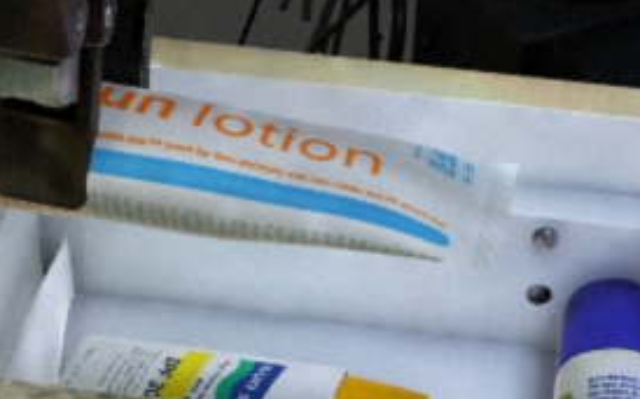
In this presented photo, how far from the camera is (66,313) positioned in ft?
2.030

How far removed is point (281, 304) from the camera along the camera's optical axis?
0.624 metres

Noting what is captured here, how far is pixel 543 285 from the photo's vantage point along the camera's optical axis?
23.65 inches

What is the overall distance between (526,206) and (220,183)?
227mm

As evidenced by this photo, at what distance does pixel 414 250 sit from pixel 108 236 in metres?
0.263

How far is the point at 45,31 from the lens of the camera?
33.8 cm

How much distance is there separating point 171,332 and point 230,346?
2.1 centimetres

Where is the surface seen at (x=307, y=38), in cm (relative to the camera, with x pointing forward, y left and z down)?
(202.8, 1.4, -17.9)

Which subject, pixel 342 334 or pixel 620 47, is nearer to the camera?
pixel 342 334

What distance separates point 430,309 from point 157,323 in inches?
3.66

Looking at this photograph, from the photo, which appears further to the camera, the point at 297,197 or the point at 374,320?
the point at 374,320

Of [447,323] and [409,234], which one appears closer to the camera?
[409,234]

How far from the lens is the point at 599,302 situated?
1.910 feet

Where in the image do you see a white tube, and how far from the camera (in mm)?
(230,171), 378 mm

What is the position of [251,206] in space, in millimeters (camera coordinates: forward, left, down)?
(376, 14, 1)

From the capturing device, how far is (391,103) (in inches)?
23.05

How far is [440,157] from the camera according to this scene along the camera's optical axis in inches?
15.96

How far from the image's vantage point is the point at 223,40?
202.0 cm
